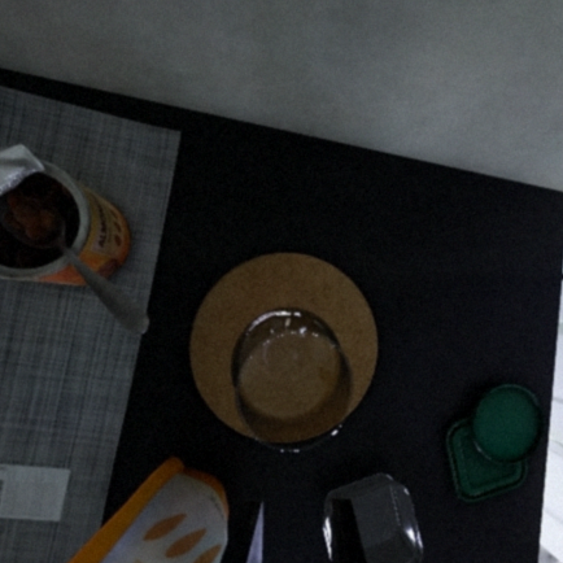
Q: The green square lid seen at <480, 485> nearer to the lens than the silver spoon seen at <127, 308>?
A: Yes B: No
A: B
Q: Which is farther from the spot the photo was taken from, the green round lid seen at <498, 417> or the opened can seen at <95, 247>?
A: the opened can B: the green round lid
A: B
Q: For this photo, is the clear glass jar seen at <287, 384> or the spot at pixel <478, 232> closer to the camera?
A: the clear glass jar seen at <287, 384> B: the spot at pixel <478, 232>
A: A
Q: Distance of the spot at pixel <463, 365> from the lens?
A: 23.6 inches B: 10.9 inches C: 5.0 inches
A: B
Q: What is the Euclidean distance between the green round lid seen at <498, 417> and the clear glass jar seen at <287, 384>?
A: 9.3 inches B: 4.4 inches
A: A
